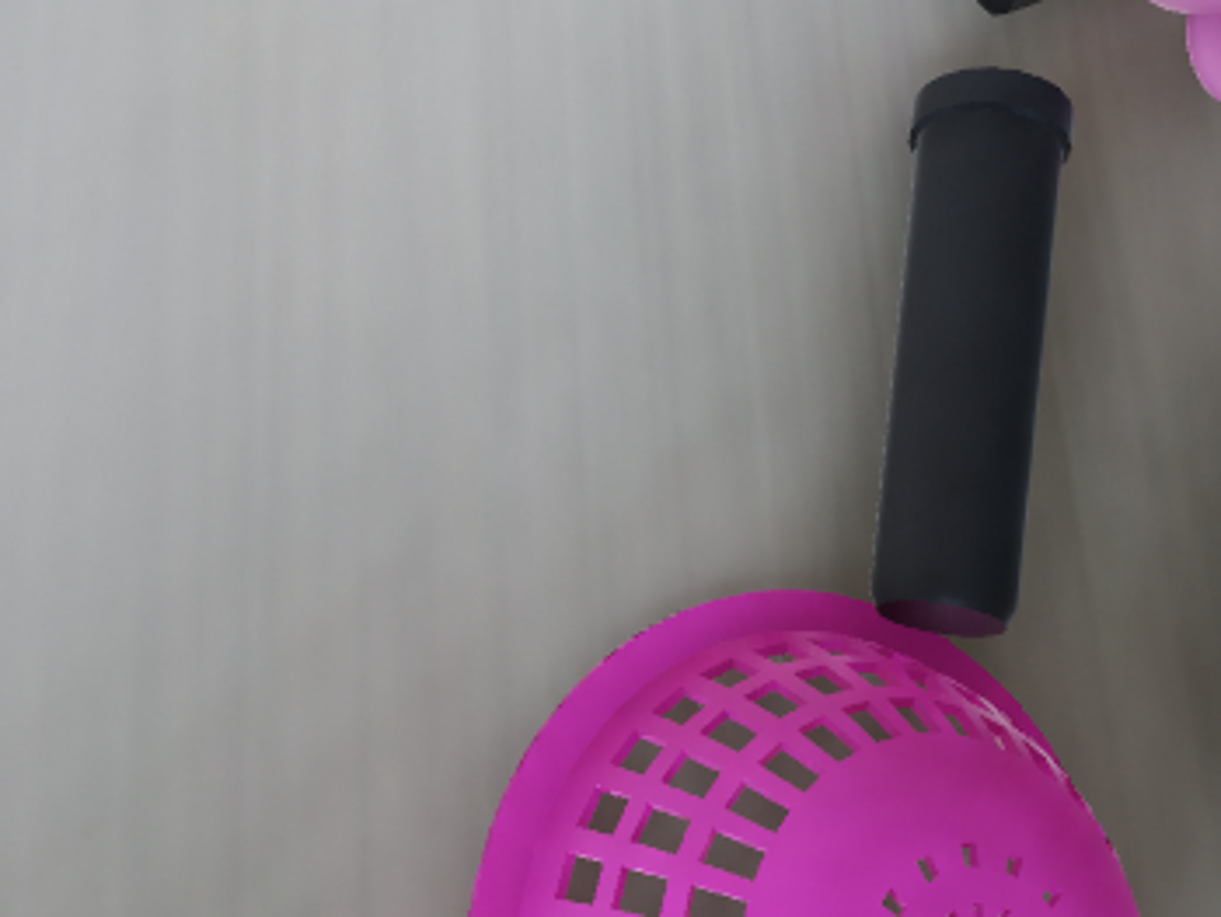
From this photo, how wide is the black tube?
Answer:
1.6 cm
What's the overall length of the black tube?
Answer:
6.8 cm
